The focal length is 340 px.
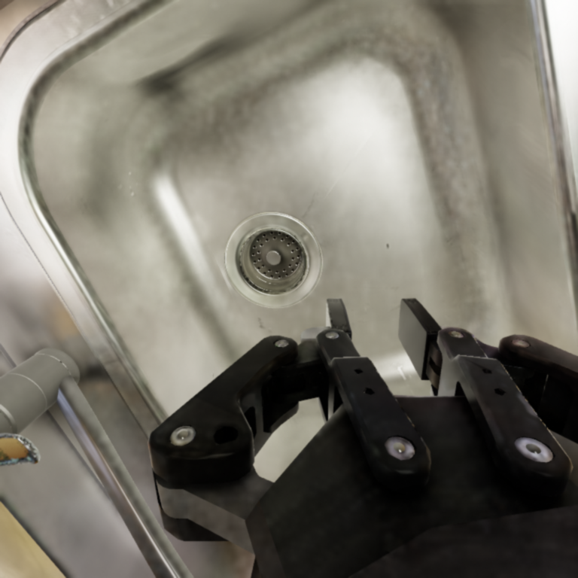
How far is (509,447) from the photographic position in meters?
0.07

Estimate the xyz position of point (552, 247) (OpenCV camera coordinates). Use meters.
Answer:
(0.181, -0.029, 0.238)

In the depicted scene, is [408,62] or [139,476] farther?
[139,476]

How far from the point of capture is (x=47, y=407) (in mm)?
286

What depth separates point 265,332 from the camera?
44.3 centimetres

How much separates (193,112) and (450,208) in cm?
28.2

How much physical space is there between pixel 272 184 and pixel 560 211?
25.6cm

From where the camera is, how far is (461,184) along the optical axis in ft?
1.11

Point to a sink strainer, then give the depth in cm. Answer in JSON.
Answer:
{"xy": [277, 260], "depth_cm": 42.1}

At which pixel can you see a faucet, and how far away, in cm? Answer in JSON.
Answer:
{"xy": [170, 564], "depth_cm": 22.0}

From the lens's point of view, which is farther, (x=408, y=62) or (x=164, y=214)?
(x=164, y=214)

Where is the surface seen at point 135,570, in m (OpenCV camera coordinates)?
(-0.169, 0.311, 0.380)

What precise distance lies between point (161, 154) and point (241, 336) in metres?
0.23

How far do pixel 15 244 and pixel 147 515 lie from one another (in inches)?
9.10

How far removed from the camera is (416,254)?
1.248ft

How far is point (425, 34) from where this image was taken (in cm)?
29.5

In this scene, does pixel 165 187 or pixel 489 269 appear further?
pixel 165 187

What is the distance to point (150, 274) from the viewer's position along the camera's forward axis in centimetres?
36.1

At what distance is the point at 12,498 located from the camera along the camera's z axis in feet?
0.96
